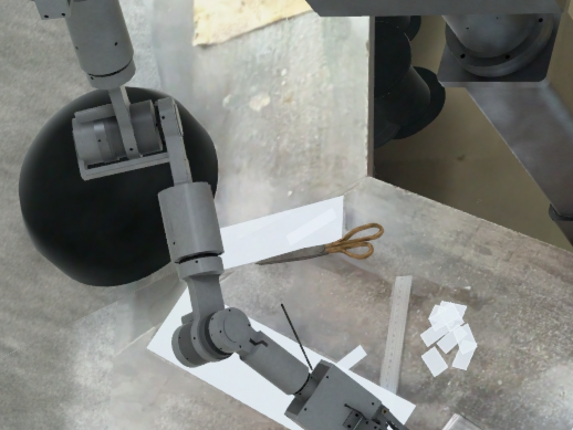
Would you say the flat white rectangular sheet at (x=268, y=239) or the point at (x=489, y=3) is farther from the camera? the flat white rectangular sheet at (x=268, y=239)
Measure the flat white rectangular sheet at (x=268, y=239) to the small white rectangle at (x=433, y=364), straight line. ~0.38 meters
Depth of the short ruler at (x=387, y=371) from the viewer? ~2.99 meters
camera to the scissors at (x=308, y=253) distance pls ~3.15 meters
